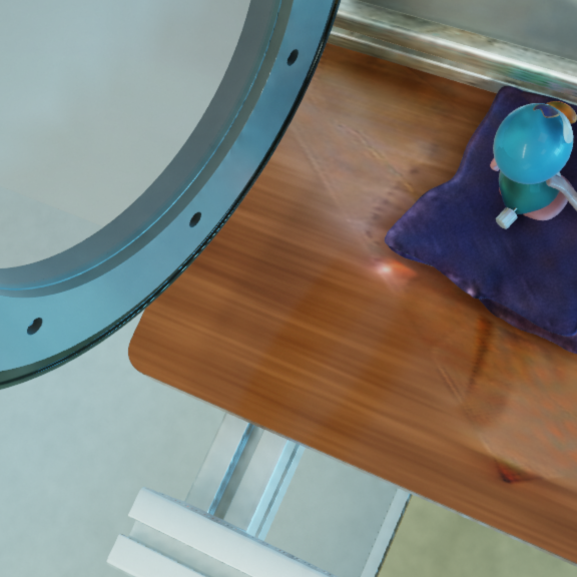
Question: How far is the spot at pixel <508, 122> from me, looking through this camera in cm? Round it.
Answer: Approximately 46 cm.

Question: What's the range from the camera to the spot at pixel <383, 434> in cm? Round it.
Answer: Approximately 51 cm.

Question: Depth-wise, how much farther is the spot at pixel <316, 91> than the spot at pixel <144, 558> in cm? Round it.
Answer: Approximately 9 cm.

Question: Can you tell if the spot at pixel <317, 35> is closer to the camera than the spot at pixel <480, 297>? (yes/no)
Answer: Yes.

